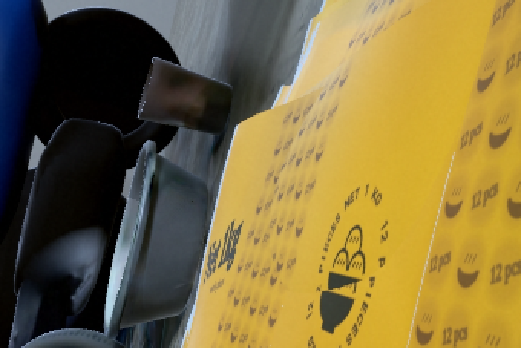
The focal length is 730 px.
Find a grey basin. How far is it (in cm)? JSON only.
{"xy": [146, 250], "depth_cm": 129.9}
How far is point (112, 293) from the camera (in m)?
1.581
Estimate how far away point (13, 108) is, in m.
1.889
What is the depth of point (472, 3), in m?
0.363
